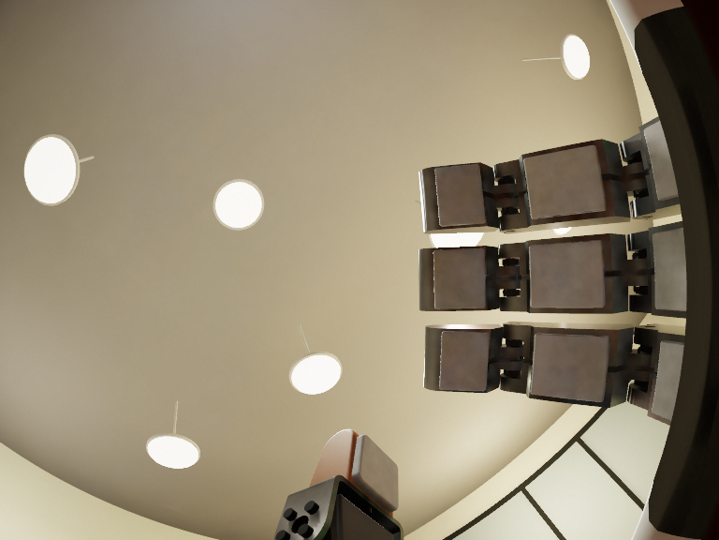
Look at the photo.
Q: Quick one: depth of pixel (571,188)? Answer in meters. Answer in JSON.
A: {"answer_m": 0.111}
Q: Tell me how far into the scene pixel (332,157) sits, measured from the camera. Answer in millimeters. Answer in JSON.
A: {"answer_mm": 1338}
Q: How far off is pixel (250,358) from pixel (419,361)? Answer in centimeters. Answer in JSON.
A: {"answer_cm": 102.1}
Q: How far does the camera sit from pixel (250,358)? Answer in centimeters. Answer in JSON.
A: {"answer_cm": 159.8}
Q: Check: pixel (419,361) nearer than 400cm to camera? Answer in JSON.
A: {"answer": true}
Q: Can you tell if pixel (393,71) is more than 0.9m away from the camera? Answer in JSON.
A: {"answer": true}
